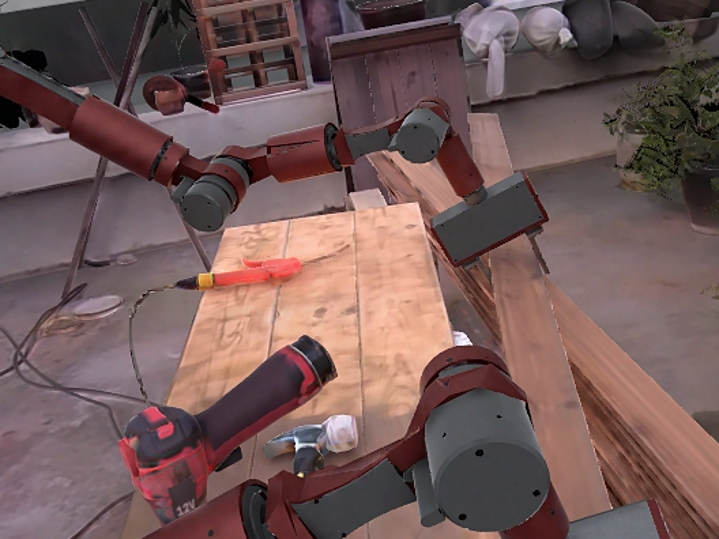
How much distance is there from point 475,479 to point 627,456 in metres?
0.609

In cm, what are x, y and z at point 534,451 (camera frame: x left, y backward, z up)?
(-8.7, -39.4, -9.1)

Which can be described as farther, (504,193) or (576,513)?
(504,193)

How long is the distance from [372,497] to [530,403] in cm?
48.5

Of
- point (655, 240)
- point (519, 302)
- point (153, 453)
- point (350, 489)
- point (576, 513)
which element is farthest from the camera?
point (655, 240)

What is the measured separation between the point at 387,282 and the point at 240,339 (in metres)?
0.246

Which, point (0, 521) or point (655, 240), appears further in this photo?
point (655, 240)

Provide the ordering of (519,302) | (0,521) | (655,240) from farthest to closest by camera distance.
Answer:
1. (655,240)
2. (0,521)
3. (519,302)

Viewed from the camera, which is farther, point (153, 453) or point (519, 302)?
point (519, 302)

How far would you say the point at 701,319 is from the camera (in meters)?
2.380

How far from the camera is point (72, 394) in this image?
8.257 feet

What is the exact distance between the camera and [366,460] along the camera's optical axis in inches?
18.15

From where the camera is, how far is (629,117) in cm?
290.4

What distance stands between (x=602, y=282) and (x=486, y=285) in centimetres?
143.8

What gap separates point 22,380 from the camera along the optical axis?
2651mm

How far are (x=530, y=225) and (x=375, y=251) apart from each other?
290 mm

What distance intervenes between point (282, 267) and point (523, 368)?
1.549 feet

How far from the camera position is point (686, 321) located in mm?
2379

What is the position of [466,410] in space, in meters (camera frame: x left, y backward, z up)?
(-0.056, -0.417, -0.074)

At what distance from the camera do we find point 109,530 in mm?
1928

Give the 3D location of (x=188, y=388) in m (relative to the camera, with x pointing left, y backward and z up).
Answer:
(0.220, -1.037, -0.154)

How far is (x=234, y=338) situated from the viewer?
1.143m

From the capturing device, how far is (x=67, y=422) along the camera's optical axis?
94.11 inches
